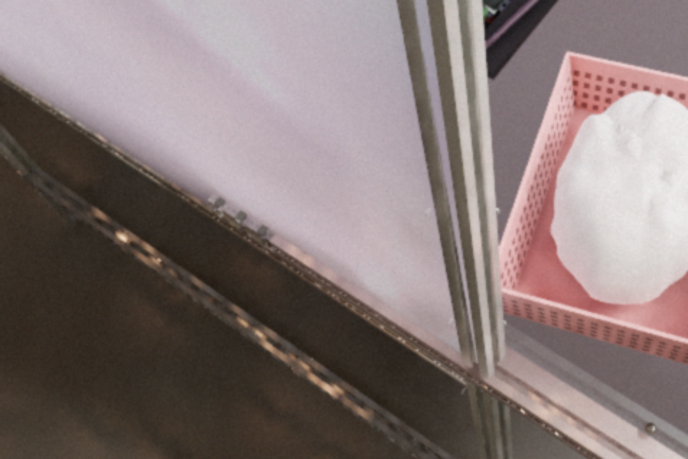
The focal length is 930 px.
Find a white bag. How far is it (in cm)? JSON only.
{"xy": [654, 195], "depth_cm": 79.5}
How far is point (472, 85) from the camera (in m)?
0.51
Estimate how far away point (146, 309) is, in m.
1.78
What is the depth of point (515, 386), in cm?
85.6
